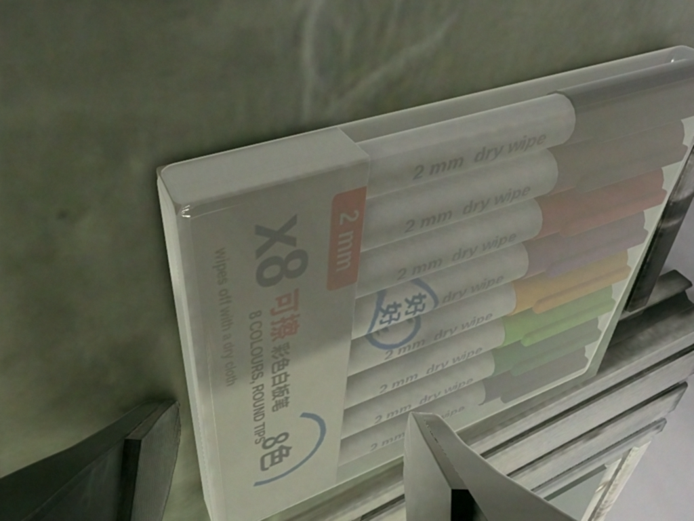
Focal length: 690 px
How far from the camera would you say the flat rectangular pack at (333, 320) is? 12.6 cm.
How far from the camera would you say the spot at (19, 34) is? 8.5 cm.
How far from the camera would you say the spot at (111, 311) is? 12.0 cm.
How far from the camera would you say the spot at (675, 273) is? 28.7 cm.
